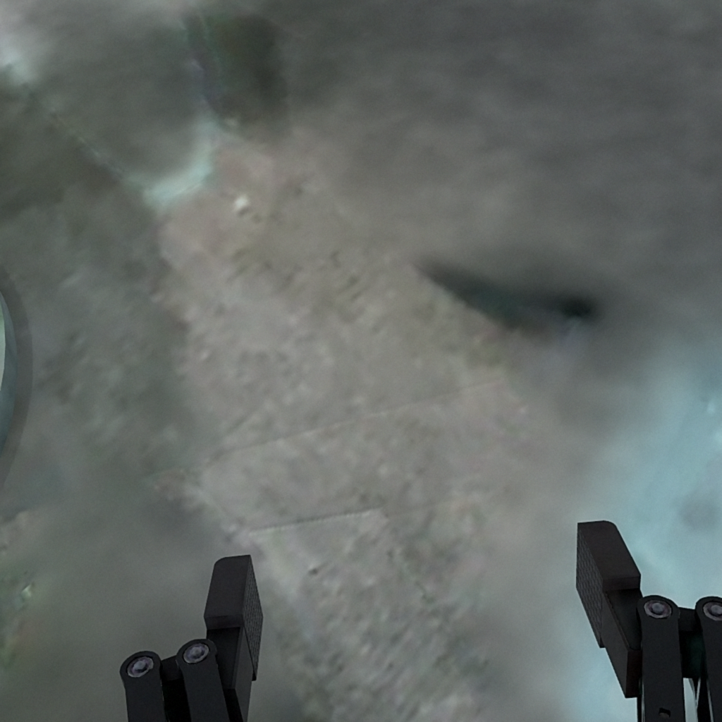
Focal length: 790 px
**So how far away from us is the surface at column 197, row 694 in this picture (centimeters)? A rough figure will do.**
~14 cm

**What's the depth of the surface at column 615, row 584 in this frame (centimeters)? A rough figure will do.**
~15 cm

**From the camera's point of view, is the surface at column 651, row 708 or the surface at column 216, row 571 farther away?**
the surface at column 216, row 571

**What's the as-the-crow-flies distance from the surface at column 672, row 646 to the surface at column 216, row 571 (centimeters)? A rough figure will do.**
~9 cm

